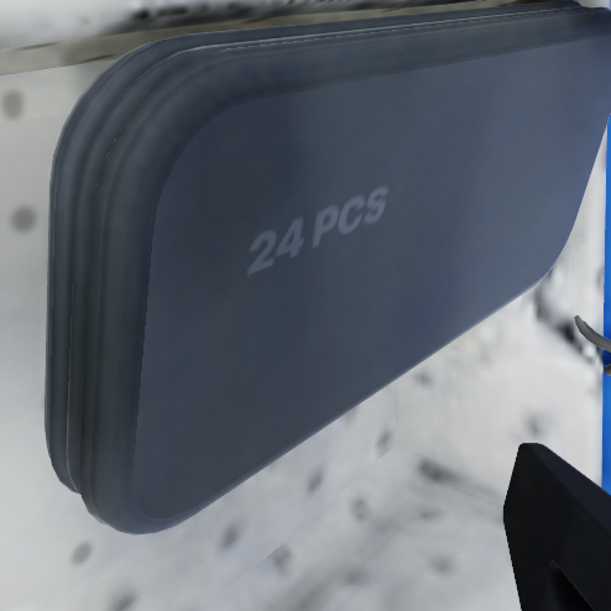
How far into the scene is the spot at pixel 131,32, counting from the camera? Approximately 12.6 centimetres.
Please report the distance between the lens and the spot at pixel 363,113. Roughly 14.4 centimetres.
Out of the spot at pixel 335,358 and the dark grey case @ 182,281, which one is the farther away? The spot at pixel 335,358 sits farther back.
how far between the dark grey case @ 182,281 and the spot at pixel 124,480 4.0 centimetres
